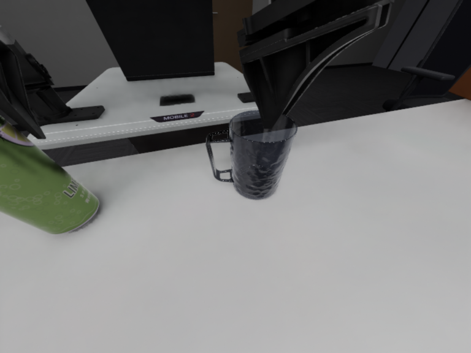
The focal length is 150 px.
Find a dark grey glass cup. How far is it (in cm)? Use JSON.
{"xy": [257, 158], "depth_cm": 15.6}
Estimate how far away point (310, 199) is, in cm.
21.7
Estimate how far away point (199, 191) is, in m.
0.228
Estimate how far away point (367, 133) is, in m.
0.341
